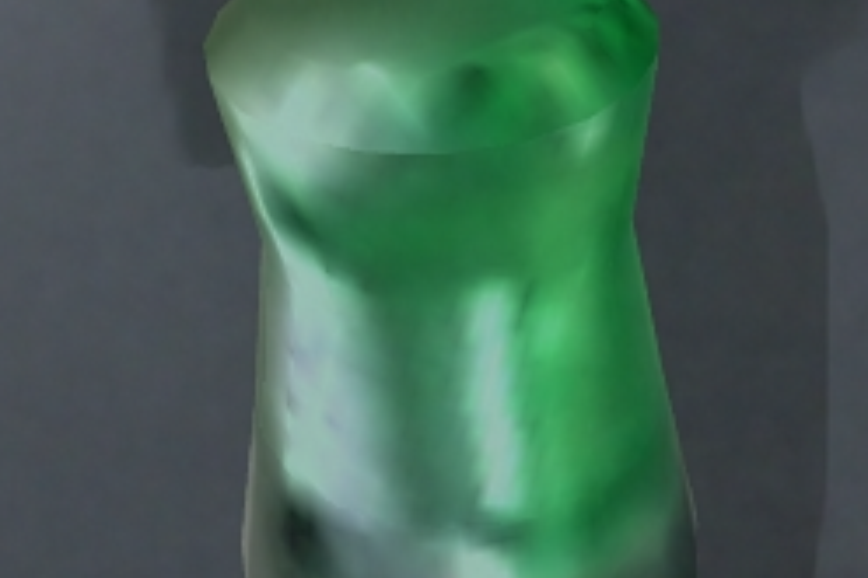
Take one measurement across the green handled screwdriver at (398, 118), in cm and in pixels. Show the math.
Actual span ≈ 2.4 cm
Endpoints: (227, 131), (650, 99)
Span in pixels = √((650 - 227)² + (131 - 99)²) = 424 px
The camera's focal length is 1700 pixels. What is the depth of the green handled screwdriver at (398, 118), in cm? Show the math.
Depth = focal length × actual span / span in pixels = 1700 × 2.4 / 424 = 9.6 cm
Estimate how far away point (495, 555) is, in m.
0.10
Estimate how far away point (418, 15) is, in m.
0.10
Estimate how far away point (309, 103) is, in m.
0.09
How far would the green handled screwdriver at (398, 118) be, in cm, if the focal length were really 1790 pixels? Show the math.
Depth = focal length × actual span / span in pixels = 1790 × 2.4 / 424 = 10.1 cm
